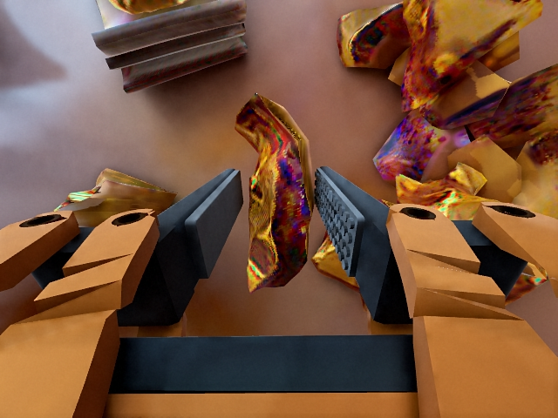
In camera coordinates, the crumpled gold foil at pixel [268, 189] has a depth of 10cm.
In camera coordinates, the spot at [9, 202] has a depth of 17cm.
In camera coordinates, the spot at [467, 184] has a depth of 15cm.
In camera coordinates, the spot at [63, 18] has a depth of 17cm.
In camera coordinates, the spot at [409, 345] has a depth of 2cm.
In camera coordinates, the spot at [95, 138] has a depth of 17cm.
